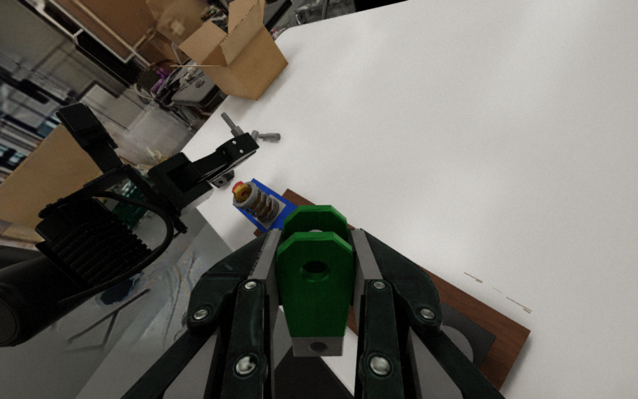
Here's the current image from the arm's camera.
- The cardboard box at 245,76 and pixel 293,358: distance?
A: 18 cm
B: 86 cm
C: 31 cm
D: 51 cm
- B: 86 cm
- how far between the green bracket at 323,260 and the spring at 263,220
A: 18 cm
B: 38 cm
C: 9 cm
- A: 18 cm
- What is the depth value of the spring at 263,220?
A: 26 cm
B: 46 cm
- A: 26 cm
- Pick the farther one: the cardboard box at 245,76 or the green bracket at 323,260.
A: the green bracket
B: the cardboard box
- B: the cardboard box
- For this image, determine the depth of pixel 617,297.
A: 7 cm
B: 4 cm
C: 16 cm
D: 10 cm
- C: 16 cm
